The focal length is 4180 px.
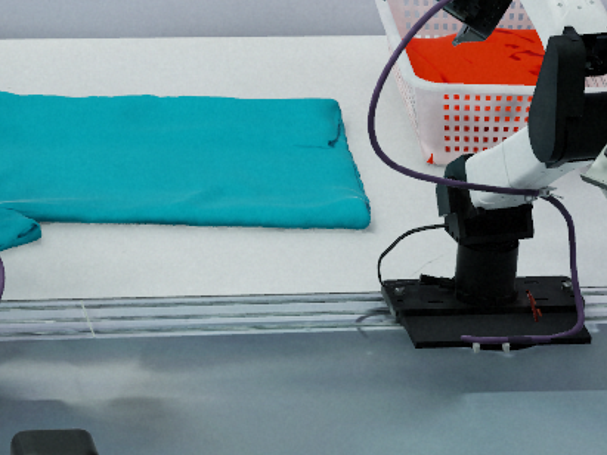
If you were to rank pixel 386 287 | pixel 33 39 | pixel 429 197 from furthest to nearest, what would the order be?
pixel 33 39
pixel 429 197
pixel 386 287

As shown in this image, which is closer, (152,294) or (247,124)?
(152,294)

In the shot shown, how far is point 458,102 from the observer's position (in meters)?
4.522

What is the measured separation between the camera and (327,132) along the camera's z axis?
4.599 meters

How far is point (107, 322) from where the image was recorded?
4154mm

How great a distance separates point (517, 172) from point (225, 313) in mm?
343

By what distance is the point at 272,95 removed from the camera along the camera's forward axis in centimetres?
473.2

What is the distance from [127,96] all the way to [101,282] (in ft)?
1.457

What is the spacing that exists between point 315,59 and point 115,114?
324mm

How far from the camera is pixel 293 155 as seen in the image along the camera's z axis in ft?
14.963

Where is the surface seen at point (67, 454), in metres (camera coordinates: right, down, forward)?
(-0.182, 0.175, 3.219)

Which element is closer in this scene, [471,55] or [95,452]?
[95,452]

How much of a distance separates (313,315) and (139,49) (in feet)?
2.343

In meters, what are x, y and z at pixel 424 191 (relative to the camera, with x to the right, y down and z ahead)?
(0.131, -0.039, 4.510)

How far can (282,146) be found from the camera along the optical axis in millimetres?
4578

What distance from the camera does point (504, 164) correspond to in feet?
13.438

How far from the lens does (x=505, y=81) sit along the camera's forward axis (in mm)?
4668

